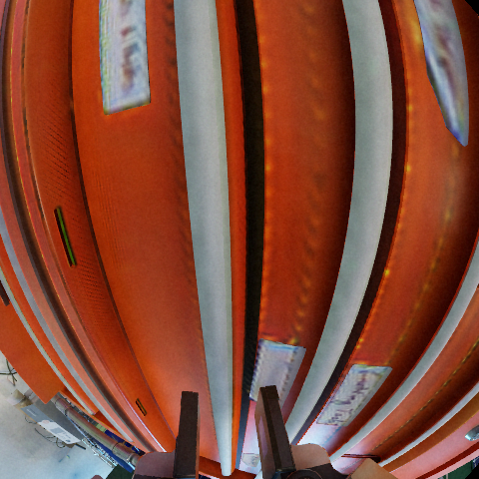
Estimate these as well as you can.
TCP to the spot at <7, 128>, side/vertical/depth components? A rough figure will do. Write numbers in words.
Answer: Left five inches, up five inches, forward one inch.
Could you tell me how far to the left or right the spot at <65, 370> is from the fingers? A rough figure will do. Write numbers in words.
Answer: Left eight inches.
The spot at <37, 333> within 4 inches of the fingers' ends?
Answer: No.
how far till the fingertips are even with the spot at <65, 370>
A rough figure will do. Write numbers in words.
Answer: Six inches.
